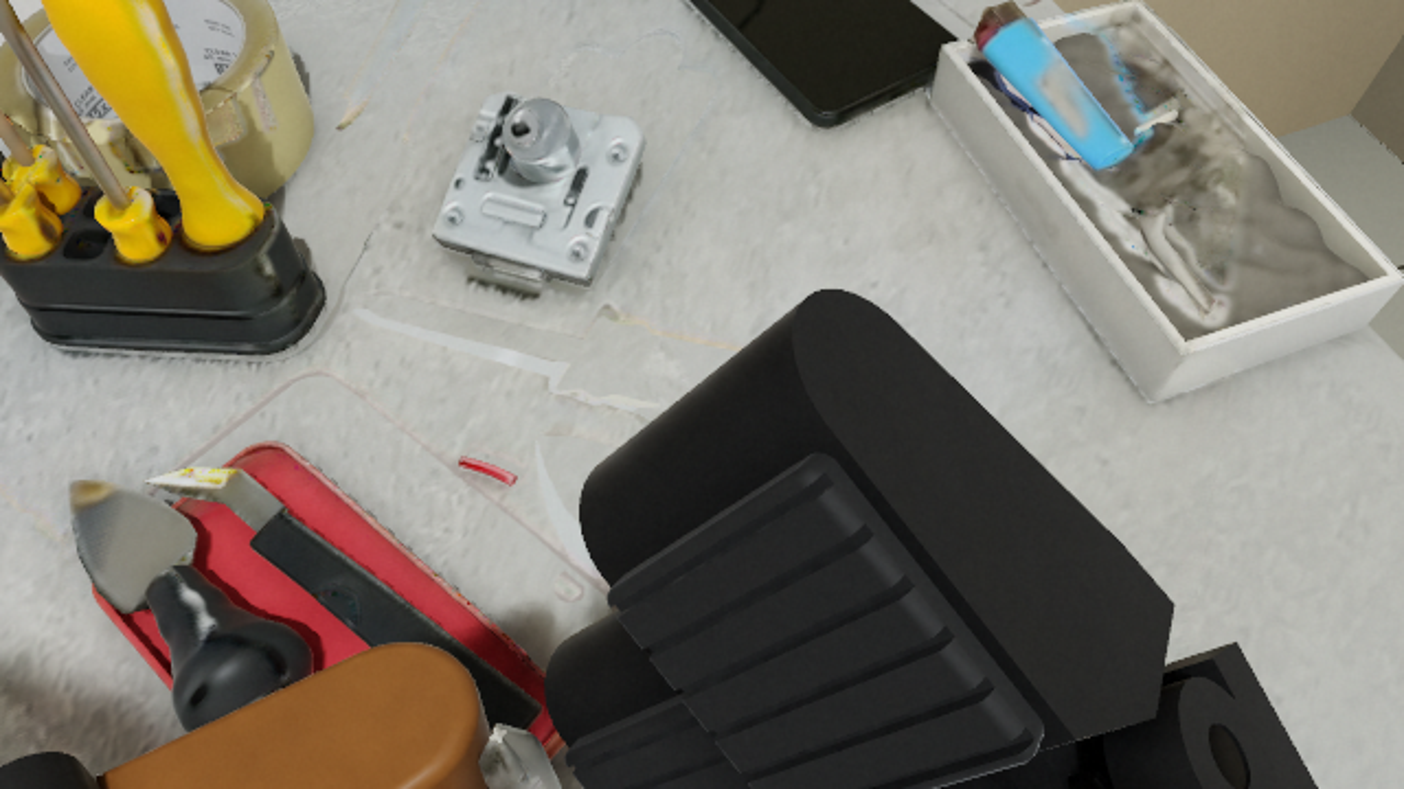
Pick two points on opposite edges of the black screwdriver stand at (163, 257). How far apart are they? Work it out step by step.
True size ≈ 5.6 cm
Endpoints: (160, 350), (166, 189)
Size in pixels = √((166 − 160)² + (350 − 189)²) = 161 px
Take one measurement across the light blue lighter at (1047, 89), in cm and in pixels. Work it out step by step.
True size ≈ 2.2 cm
Endpoints: (1031, 106), (1071, 67)
Size in pixels = √((1071 − 1031)² + (106 − 67)²) = 56 px
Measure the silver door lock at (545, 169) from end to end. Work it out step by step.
True size ≈ 6.6 cm
Endpoints: (508, 271), (569, 107)
Size in pixels = √((569 − 508)² + (271 − 107)²) = 175 px
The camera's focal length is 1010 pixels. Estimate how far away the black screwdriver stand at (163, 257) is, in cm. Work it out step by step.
Depth = focal length × true size ÷ size in pixels = 1010 × 5.6 ÷ 161 = 35.1 cm
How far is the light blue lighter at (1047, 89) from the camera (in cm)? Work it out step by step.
Depth = focal length × true size ÷ size in pixels = 1010 × 2.2 ÷ 56 = 39.7 cm
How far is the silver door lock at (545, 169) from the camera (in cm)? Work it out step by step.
Depth = focal length × true size ÷ size in pixels = 1010 × 6.6 ÷ 175 = 38.1 cm
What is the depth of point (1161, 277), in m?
0.353
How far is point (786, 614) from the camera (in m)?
0.058
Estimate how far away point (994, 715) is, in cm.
5.3
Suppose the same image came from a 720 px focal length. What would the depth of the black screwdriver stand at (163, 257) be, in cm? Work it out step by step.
Depth = focal length × true size ÷ size in pixels = 720 × 5.6 ÷ 161 = 25.0 cm
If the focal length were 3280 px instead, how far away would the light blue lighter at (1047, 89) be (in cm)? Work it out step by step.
Depth = focal length × true size ÷ size in pixels = 3280 × 2.2 ÷ 56 = 128.9 cm
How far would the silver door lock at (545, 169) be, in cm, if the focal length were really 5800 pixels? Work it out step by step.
Depth = focal length × true size ÷ size in pixels = 5800 × 6.6 ÷ 175 = 218.7 cm
